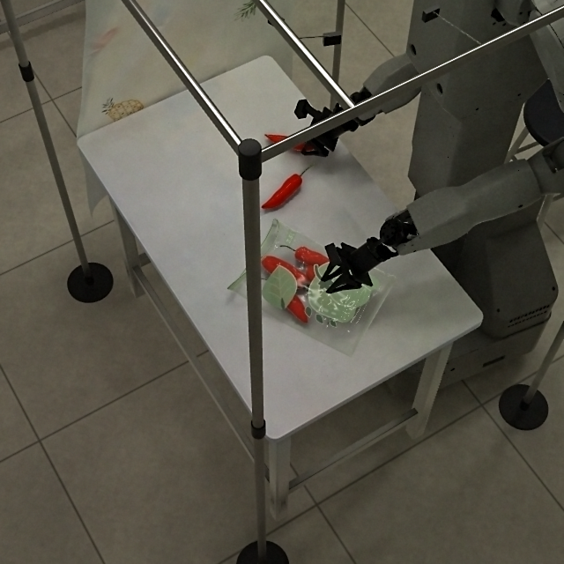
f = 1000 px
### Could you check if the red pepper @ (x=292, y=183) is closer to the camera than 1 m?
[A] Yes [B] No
B

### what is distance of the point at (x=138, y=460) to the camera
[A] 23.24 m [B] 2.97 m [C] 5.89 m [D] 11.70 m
B

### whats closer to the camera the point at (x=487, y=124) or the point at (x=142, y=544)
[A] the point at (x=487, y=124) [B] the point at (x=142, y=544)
A

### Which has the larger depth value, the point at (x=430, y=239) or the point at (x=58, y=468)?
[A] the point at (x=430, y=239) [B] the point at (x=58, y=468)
B

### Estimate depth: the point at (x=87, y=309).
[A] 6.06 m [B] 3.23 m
B

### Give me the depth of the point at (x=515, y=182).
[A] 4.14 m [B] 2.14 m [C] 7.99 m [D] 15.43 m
B

